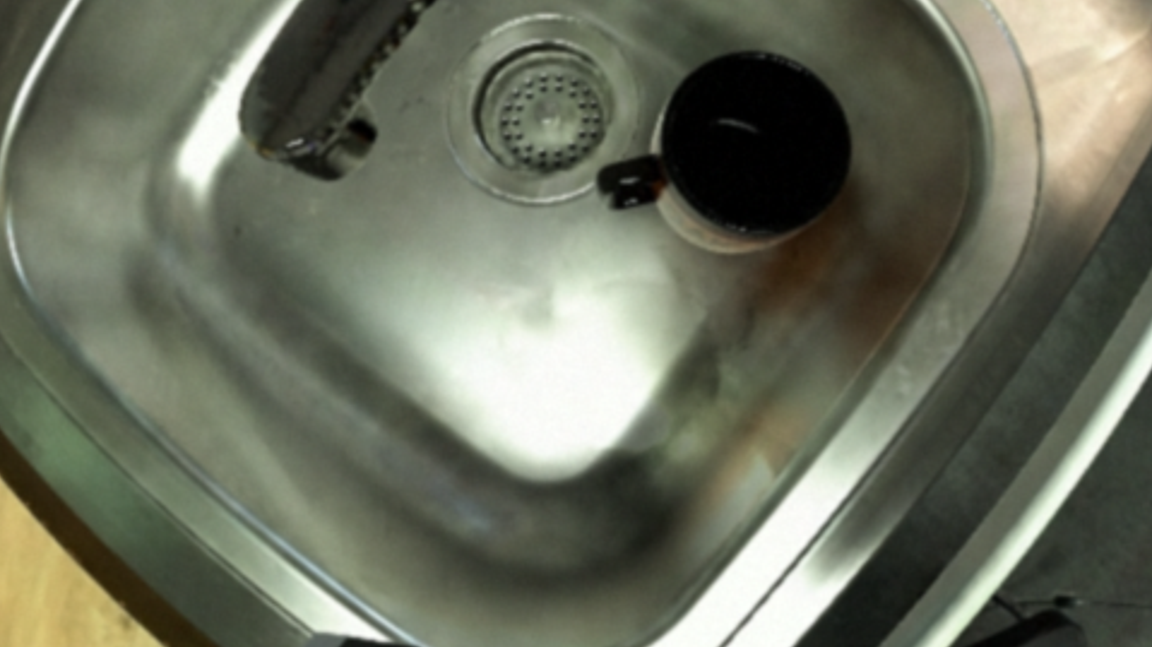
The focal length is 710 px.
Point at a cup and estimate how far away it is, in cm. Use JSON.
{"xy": [749, 123], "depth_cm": 38.8}
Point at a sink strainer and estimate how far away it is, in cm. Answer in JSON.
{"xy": [554, 95], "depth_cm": 41.3}
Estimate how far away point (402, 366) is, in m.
0.41
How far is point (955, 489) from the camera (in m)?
1.24
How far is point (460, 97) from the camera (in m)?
0.39
